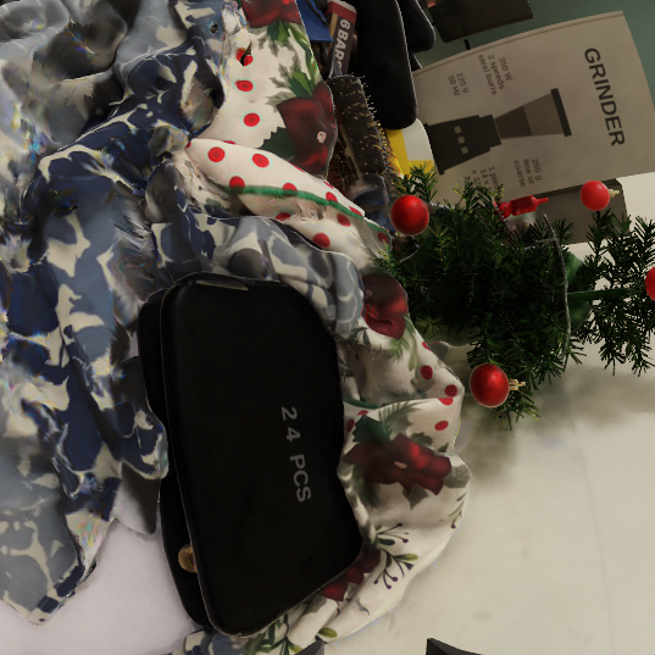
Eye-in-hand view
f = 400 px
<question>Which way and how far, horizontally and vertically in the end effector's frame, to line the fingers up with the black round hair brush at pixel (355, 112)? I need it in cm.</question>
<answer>0.8 cm to the left, 36.1 cm up.</answer>
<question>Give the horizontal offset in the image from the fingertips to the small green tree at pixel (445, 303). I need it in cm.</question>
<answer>8.2 cm to the right.</answer>
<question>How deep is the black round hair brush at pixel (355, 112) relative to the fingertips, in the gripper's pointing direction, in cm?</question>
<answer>About 11.1 cm.</answer>
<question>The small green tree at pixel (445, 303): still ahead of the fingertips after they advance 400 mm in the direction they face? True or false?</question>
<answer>False.</answer>
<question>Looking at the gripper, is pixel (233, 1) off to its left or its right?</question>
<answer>Left.</answer>
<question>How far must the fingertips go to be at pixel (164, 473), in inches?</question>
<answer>About 5.9 in.</answer>
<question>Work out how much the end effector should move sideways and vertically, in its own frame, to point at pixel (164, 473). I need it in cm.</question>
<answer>12.0 cm to the left, 7.1 cm up.</answer>
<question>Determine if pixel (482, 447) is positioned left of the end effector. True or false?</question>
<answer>False.</answer>
